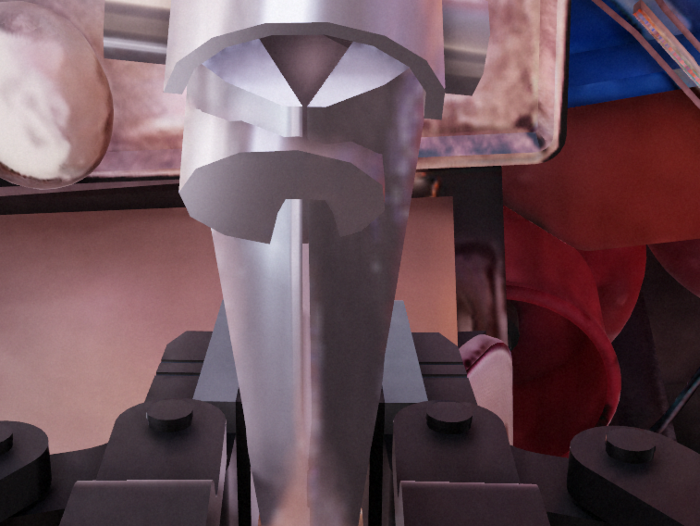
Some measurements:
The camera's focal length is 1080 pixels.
[request] What's the as-the-crow-flies distance from the mottled rounded food near (55, 100) to the spot at pixel (141, 230)?
[reply] approx. 8.7 cm
[request] Looking at this photo, what's the depth of the mottled rounded food near (55, 100)?
[reply] approx. 49.4 cm
[request] How far away does the spot at pixel (55, 364) sit from the point where this was shot?
[reply] approx. 49.4 cm
[request] Can you tell how far the spot at pixel (539, 395) is from the camera?
[reply] approx. 100.7 cm
[request] How far is the spot at pixel (539, 395) located from the spot at pixel (614, 249)?
[reply] approx. 15.1 cm
[request] Which has more distance from the camera: the spot at pixel (676, 95) or the spot at pixel (580, 254)?
[reply] the spot at pixel (580, 254)
